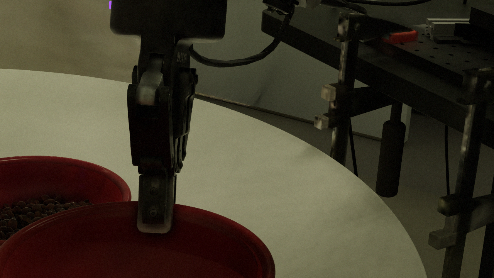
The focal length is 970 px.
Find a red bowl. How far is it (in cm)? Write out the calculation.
Location: (211, 245)
Edge pixels: (86, 218), (253, 254)
Size in the image = sqrt((253 - 86)^2 + (254 - 218)^2) = 171 px
Physical size ≈ 11.3 cm
Distance = focal length * physical size / size in the image = 970 * 11.3 / 171 = 64.1 cm
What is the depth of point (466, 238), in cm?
247.6
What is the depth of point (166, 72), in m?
0.586
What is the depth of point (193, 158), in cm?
99.8
